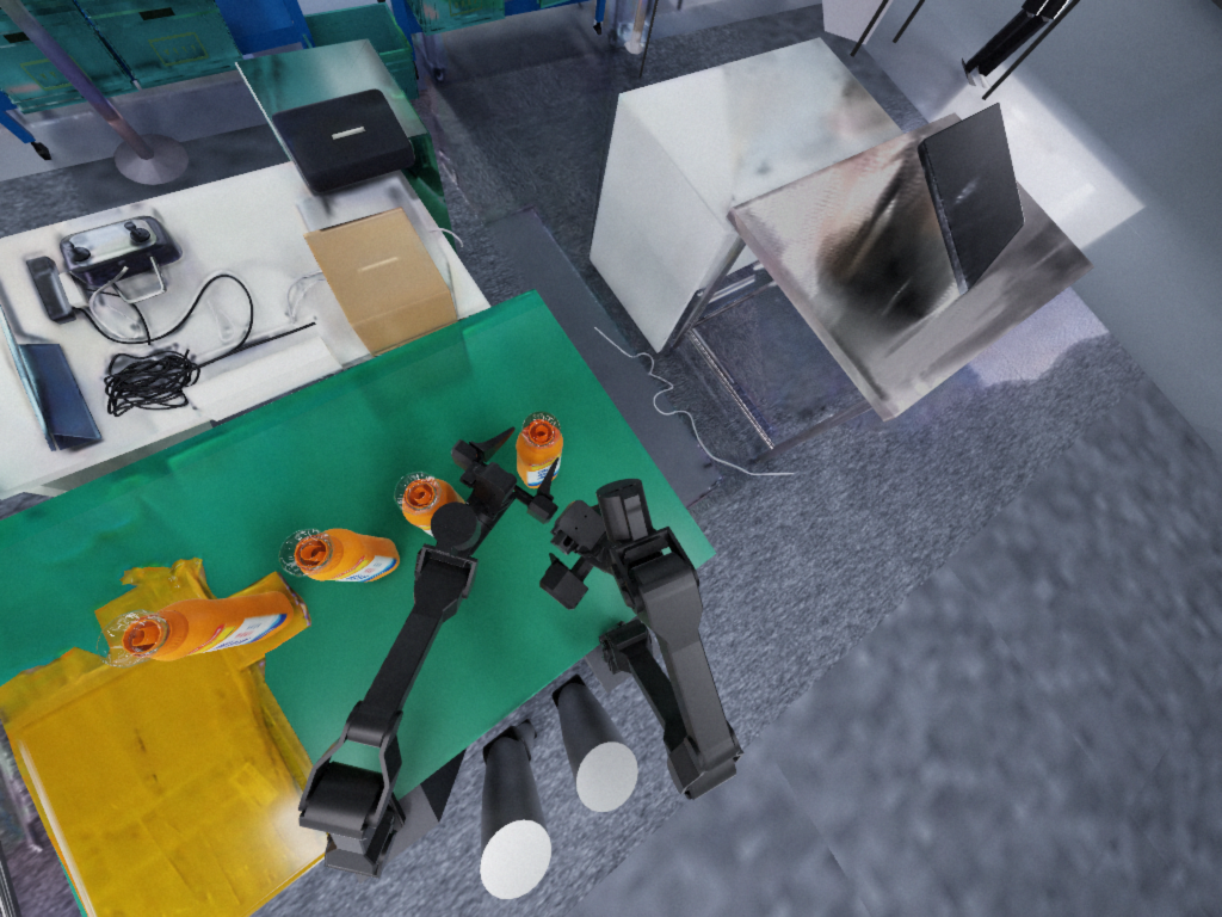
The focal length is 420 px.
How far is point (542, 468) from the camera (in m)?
0.782
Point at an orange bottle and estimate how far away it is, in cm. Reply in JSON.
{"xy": [269, 609], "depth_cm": 70.1}
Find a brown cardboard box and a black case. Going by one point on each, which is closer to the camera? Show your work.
Brown cardboard box: at (393, 295), depth ≈ 87.3 cm
Black case: at (378, 143), depth ≈ 105.3 cm
Depths: 87.3 < 105.3
Closer to the camera: brown cardboard box
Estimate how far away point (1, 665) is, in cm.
68.9
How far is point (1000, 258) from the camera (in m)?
1.417
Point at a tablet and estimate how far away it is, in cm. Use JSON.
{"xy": [43, 364], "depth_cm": 80.9}
